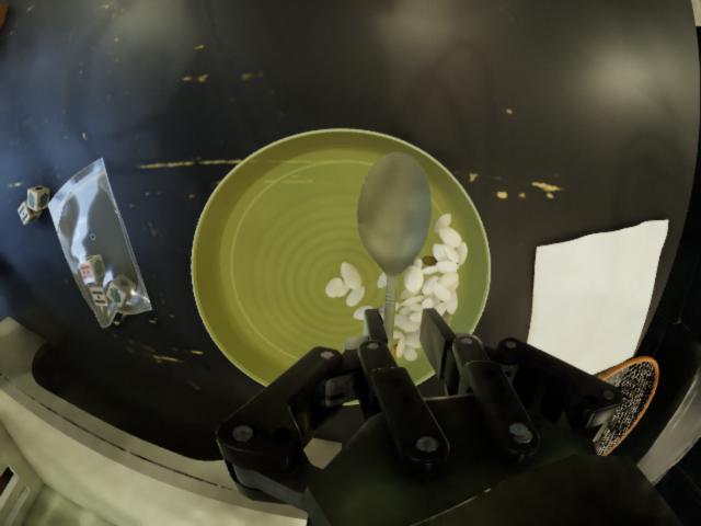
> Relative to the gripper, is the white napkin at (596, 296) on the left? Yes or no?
No.
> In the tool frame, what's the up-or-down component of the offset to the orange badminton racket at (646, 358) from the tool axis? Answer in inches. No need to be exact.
4 inches down.
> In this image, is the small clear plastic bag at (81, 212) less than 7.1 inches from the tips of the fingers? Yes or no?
No.
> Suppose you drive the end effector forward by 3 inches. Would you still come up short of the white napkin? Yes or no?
No.
